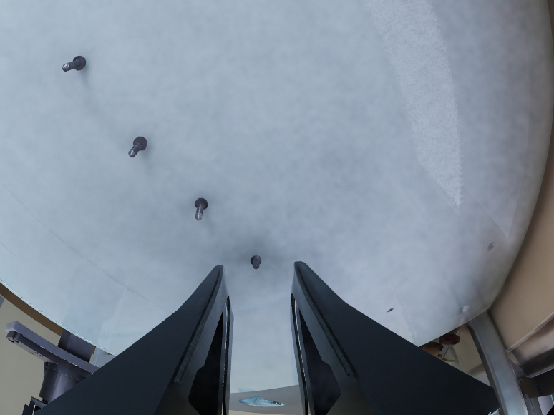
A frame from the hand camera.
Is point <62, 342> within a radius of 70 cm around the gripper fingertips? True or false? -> True
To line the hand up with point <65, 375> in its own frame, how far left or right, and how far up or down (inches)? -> Go 9.9 in to the left and 9.5 in down.
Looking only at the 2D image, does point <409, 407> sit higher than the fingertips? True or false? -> False.
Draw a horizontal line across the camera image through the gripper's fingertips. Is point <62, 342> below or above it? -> In the camera image, point <62, 342> is below the gripper's fingertips.
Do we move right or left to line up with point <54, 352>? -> I'd say left.
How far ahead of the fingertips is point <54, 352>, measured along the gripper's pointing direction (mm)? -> Around 33 mm forward.
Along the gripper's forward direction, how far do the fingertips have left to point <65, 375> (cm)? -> About 1.6 cm along the axis.
